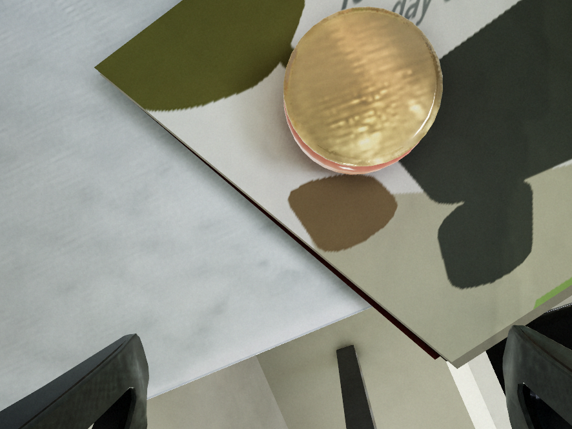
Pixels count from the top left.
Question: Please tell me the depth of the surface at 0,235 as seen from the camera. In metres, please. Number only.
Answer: 0.218

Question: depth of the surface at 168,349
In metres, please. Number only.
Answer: 0.214

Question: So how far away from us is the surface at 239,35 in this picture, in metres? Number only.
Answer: 0.175

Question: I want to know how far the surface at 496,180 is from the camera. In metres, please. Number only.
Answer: 0.171

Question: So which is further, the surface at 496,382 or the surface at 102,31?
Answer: surface at 496,382

